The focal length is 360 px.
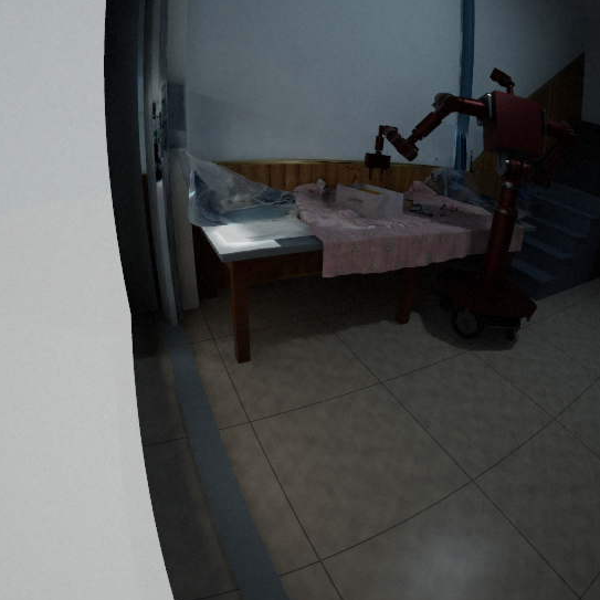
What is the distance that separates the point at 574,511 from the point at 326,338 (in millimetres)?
1393

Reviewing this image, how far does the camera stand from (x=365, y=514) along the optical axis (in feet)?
3.13

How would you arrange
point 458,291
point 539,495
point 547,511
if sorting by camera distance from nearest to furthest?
1. point 547,511
2. point 539,495
3. point 458,291

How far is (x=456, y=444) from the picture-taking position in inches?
47.10

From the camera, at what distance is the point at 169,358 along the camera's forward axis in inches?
63.13

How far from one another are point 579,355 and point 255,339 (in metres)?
1.93

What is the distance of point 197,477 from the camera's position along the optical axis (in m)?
1.04

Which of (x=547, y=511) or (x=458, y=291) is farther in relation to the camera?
(x=458, y=291)

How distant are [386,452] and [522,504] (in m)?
0.54

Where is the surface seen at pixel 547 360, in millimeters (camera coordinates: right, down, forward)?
(1391, 333, 1663)

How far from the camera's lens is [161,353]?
163.7 cm

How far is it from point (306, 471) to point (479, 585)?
0.68 m

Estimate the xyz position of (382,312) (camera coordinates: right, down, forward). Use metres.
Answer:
(0.490, 0.071, 2.083)

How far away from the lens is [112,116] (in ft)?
4.71

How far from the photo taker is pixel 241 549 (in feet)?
2.68

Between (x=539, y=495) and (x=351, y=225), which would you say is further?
(x=351, y=225)

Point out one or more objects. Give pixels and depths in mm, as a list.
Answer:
- pink cloth (357, 248): 1511 mm
- white cardboard box (370, 207): 1787 mm

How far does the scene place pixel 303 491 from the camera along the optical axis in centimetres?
103.0
